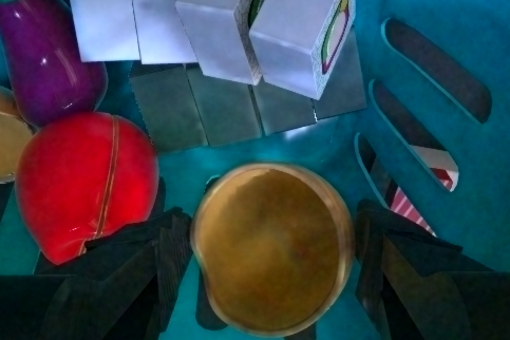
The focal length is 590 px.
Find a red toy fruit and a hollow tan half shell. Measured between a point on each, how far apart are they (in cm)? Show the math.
Red toy fruit: pixel (52, 183), depth ≈ 20.4 cm
Hollow tan half shell: pixel (271, 211), depth ≈ 17.6 cm
Offset across the image ≈ 7.7 cm
Depth offset = 20.4 − 17.6 = 2.8 cm
Total distance = √(offset across the image² + depth offset²) = √(7.7² + 2.8²) = 8.2 cm
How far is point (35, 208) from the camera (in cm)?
20.4
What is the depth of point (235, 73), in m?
0.210
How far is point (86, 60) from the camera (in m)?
0.216
